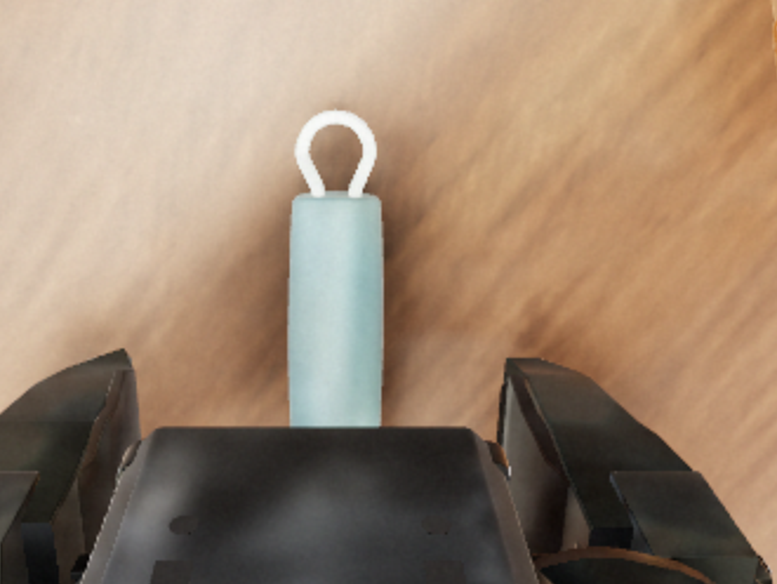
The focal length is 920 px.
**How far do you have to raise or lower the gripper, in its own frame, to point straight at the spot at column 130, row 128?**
Up: 4.3cm.

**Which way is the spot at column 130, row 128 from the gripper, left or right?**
Left.

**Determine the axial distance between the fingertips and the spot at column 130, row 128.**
1.2cm.

